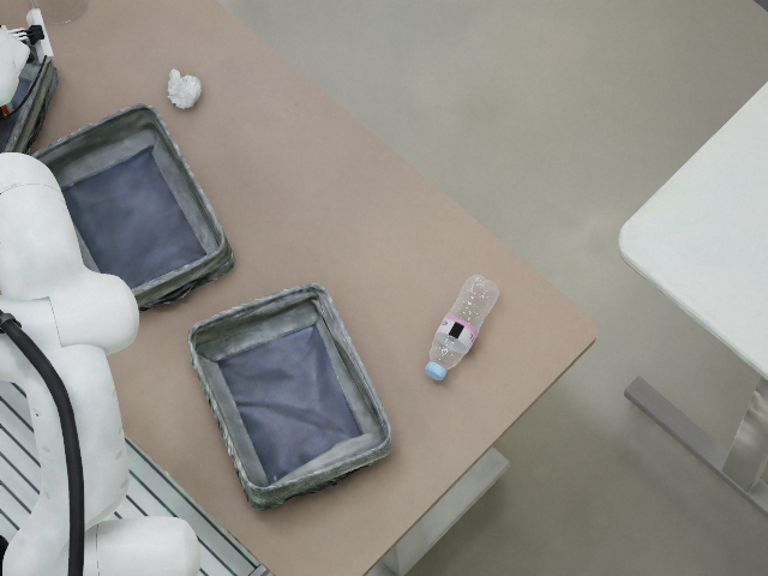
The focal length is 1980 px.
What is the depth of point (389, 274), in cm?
299.1
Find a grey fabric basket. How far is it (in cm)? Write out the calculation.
Position in the image: (279, 445)
Opposite edges: (253, 300), (329, 488)
Size in pixels = sqrt((329 - 253)**2 + (488 - 300)**2) = 203 px
True size ~ 29.6 cm
Distance from the camera = focal length * true size / size in pixels = 1980 * 29.6 / 203 = 288.7 cm
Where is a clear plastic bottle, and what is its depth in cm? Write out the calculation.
Position in the image: (484, 293)
Opposite edges: (439, 364), (486, 279)
Size in pixels = sqrt((486 - 439)**2 + (364 - 279)**2) = 97 px
True size ~ 14.7 cm
Distance from the camera = focal length * true size / size in pixels = 1980 * 14.7 / 97 = 300.1 cm
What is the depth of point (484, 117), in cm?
409.7
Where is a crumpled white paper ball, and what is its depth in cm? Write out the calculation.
Position in the image: (183, 99)
Opposite edges: (168, 84), (198, 97)
Size in pixels = sqrt((198 - 168)**2 + (97 - 84)**2) = 33 px
True size ~ 5.2 cm
Distance from the camera = focal length * true size / size in pixels = 1980 * 5.2 / 33 = 312.0 cm
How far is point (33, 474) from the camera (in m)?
3.027
